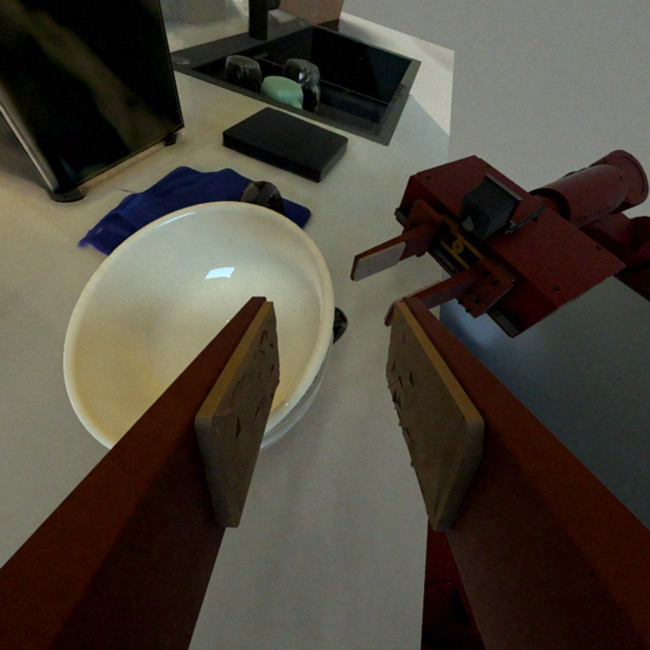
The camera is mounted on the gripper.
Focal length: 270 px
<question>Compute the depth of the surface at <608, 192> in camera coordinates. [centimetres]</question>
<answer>The surface at <608, 192> sits about 22.5cm away.</answer>
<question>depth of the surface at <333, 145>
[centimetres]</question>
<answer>38.7cm.</answer>
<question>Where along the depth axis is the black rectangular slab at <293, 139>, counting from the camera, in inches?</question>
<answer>Estimated at 14.7in.</answer>
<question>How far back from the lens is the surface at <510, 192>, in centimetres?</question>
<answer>15.5cm, roughly.</answer>
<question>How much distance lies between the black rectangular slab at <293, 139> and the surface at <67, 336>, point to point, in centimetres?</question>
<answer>Roughly 37.8cm.</answer>
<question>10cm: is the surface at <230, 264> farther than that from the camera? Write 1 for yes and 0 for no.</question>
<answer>1</answer>
